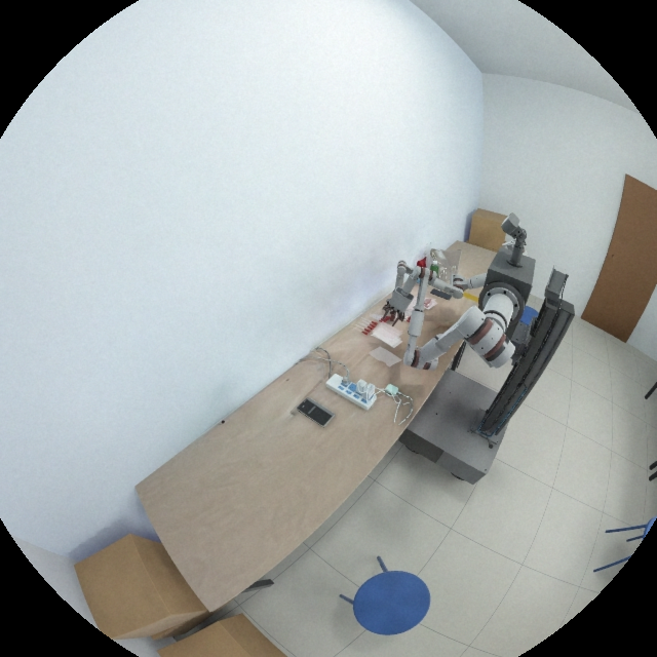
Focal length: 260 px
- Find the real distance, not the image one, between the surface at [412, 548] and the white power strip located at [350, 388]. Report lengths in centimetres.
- about 107.9 cm
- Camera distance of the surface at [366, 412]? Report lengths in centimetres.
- about 106.0 cm
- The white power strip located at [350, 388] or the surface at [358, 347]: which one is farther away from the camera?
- the surface at [358, 347]
